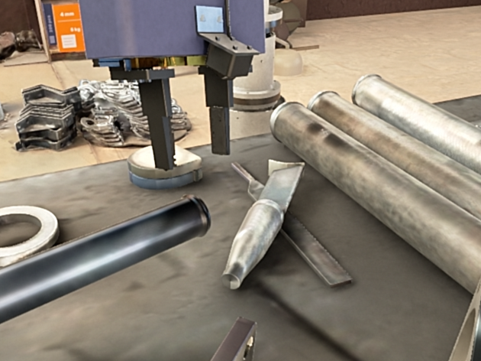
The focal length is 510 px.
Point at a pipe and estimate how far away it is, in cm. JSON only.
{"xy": [146, 231], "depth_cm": 34.8}
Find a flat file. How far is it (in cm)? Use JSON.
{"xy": [311, 255], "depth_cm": 46.8}
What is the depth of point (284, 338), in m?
0.39
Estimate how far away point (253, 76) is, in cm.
105.1
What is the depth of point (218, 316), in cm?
40.5
